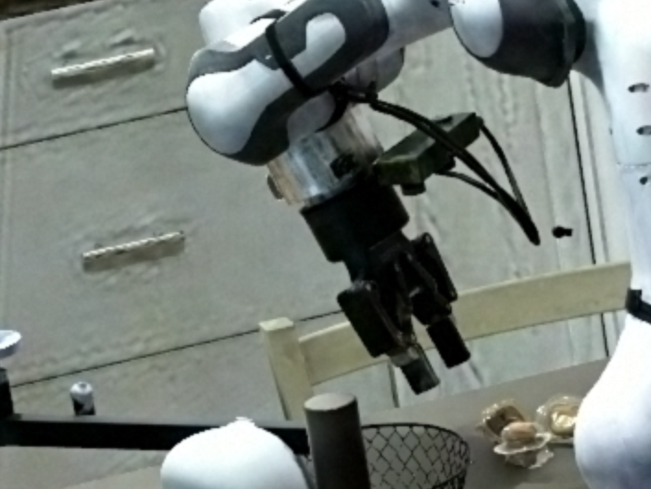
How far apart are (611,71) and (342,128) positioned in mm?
505

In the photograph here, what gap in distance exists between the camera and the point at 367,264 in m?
3.998

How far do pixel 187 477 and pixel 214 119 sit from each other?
0.645 meters

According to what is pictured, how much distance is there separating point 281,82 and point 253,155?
8.9 centimetres

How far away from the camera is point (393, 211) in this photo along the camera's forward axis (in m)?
4.008

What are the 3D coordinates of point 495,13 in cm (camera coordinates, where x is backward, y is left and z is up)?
(-352.5, -11.8, 16.0)

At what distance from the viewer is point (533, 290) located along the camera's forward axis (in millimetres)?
4601

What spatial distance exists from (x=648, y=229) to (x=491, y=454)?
720 mm

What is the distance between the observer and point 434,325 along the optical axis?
13.347ft

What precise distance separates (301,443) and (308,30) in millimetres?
574

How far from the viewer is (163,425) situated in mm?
3331

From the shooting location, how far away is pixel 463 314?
4589mm

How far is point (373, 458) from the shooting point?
4.247 m

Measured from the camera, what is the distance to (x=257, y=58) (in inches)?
150.40

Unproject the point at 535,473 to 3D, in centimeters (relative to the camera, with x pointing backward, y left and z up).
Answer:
(-414.8, -17.2, -18.7)

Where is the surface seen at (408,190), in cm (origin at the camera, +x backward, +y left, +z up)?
(-395.9, -6.5, 4.2)

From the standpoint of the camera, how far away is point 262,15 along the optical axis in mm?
3909

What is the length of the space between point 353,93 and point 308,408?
27.64 inches
